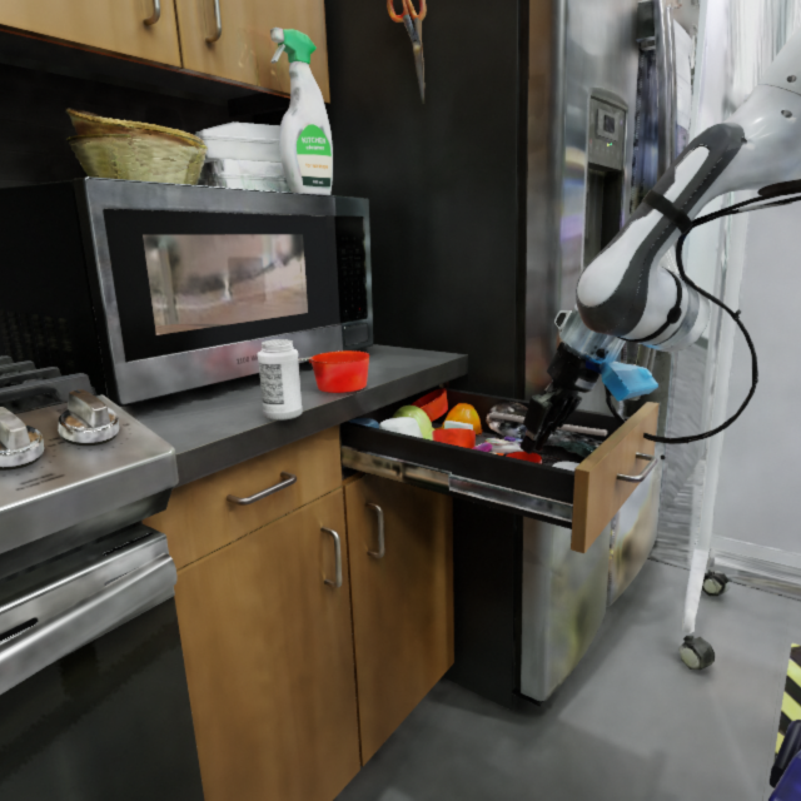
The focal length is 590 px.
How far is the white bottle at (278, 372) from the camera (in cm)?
79.4
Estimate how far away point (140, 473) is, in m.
0.547
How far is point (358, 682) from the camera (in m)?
1.095
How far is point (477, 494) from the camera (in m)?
0.866
